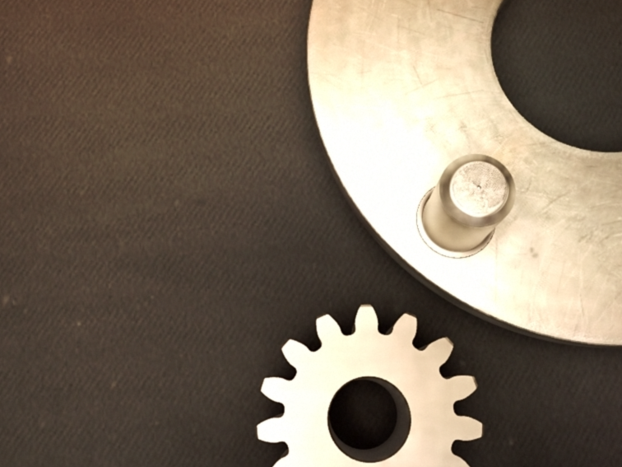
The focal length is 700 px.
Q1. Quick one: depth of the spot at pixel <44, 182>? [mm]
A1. It's roughly 169 millimeters from the lens.

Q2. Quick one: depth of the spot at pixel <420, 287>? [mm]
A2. It's roughly 161 millimeters from the lens.

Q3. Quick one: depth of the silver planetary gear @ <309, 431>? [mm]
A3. It's roughly 130 millimeters from the lens.

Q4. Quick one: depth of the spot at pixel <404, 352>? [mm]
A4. It's roughly 133 millimeters from the lens.

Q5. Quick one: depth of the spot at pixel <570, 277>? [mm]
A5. It's roughly 152 millimeters from the lens.

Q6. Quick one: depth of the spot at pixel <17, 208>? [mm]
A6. It's roughly 168 millimeters from the lens.

